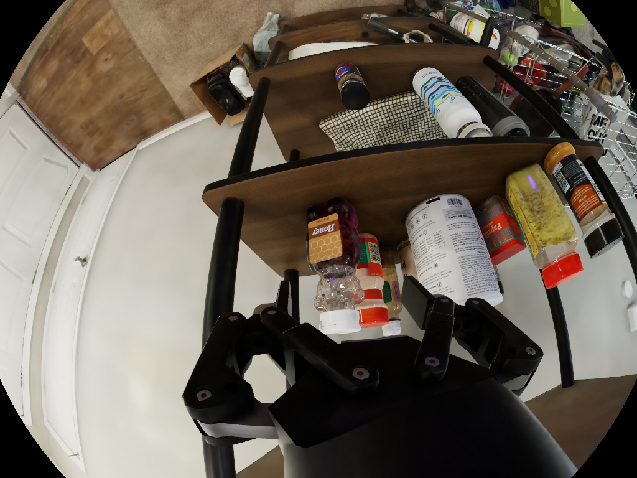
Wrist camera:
the white water bottle at x=461, y=112 vs the spice bottle at x=586, y=200 nearer camera: the spice bottle
the seasoning bottle at x=538, y=217 depth from viewpoint: 19.0 cm
depth of the honey bottle at x=334, y=224: 25.7 cm
depth difference (pixel x=275, y=2 farther than the white round canister at x=465, y=253): 44.7 cm
depth of pixel x=305, y=339: 8.4 cm
depth margin pixel x=372, y=112 over pixel x=424, y=355: 44.4 cm
